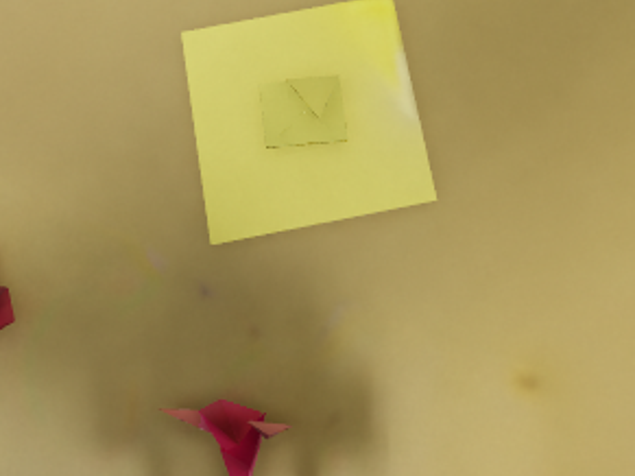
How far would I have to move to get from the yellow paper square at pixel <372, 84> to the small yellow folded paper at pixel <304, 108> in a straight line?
1.3 inches
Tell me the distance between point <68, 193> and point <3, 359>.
2.9 inches
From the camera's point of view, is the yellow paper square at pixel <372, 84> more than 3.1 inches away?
yes
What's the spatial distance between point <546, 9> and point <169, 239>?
8.1 inches
